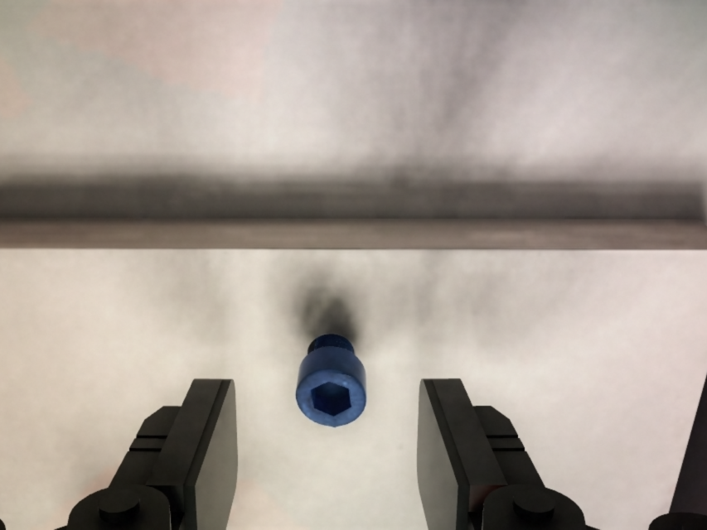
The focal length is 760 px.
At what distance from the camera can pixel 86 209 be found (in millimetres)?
149

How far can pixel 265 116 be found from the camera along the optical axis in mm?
141

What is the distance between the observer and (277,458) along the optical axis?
16.1 cm

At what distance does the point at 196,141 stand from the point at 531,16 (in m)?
0.07

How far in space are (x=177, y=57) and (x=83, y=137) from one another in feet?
0.08

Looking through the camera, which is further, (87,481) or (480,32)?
(87,481)

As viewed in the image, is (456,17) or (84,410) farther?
(84,410)

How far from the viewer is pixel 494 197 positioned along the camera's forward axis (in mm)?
150

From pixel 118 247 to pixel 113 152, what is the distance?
0.76 inches

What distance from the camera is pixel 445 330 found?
0.15 m

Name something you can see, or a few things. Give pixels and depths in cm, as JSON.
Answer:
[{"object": "small blue bolt", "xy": [328, 368], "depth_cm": 13.4}]

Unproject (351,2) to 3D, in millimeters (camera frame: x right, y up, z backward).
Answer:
(0, 46, -132)

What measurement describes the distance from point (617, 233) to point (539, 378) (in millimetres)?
32

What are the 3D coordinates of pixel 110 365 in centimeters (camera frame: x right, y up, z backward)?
(-4.8, -2.0, -14.9)

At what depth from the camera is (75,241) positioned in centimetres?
14.0

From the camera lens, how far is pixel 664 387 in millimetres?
154

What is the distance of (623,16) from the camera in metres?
0.14
